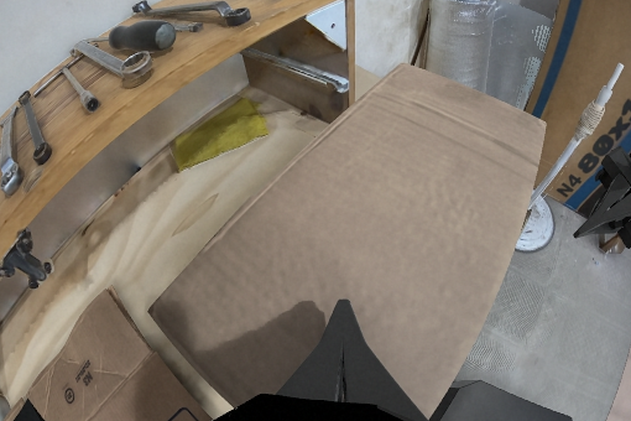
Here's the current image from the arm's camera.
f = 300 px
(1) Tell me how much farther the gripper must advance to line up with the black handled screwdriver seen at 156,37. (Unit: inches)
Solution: roughly 6.1 inches
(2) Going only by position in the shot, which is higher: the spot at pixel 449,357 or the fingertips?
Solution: the fingertips
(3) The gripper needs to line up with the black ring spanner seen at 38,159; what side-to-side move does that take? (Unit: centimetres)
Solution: 24.0 centimetres to the left
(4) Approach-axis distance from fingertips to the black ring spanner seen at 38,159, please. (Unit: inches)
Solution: roughly 1.8 inches
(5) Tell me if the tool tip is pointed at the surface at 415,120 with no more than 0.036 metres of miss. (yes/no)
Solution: no
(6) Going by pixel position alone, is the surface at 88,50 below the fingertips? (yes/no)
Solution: no
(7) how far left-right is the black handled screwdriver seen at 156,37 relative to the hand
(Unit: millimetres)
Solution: 171 millimetres to the left
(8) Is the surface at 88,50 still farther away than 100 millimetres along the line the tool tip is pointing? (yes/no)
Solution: yes
